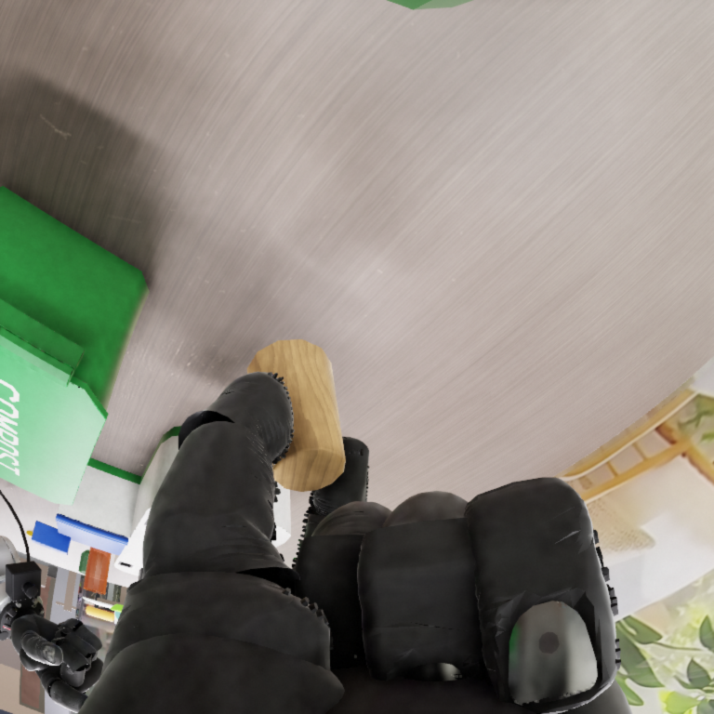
Say the depth of the spot at pixel <184, 362>. Report lengths in centimetres.
The z-distance from the camera to the spot at pixel <184, 362> is 20.7 cm.

So how far away from us is the spot at pixel <137, 138> in this picture in centimetres?
As far as I can tell, the spot at pixel <137, 138> is 11.6 cm from the camera.

Range to the spot at pixel <448, 376> in centimetres?
From the lens, the spot at pixel <448, 376> is about 24.3 cm away.

Tell me: the spot at pixel <451, 111> or the spot at pixel <599, 569>, which is nearer the camera?
From the camera's viewpoint, the closer of the spot at pixel <451, 111> and the spot at pixel <599, 569> is the spot at pixel <599, 569>.

how far away is the spot at pixel <225, 103> from the camera in this shot
Report lengths in centimetres.
The camera's distance to the spot at pixel <225, 103> comes out to 11.5 cm.

